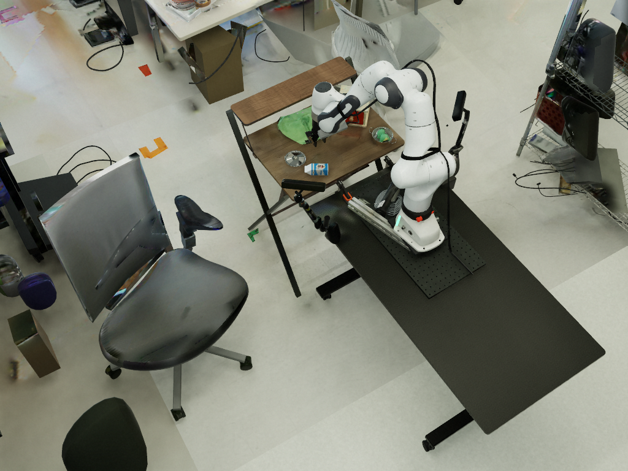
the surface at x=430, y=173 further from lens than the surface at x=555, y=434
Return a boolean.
False
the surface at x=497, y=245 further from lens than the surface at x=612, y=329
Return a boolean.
False
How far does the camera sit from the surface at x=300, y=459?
3.18 m
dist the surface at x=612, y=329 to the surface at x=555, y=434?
0.67 m
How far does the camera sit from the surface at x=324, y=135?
3.00 m
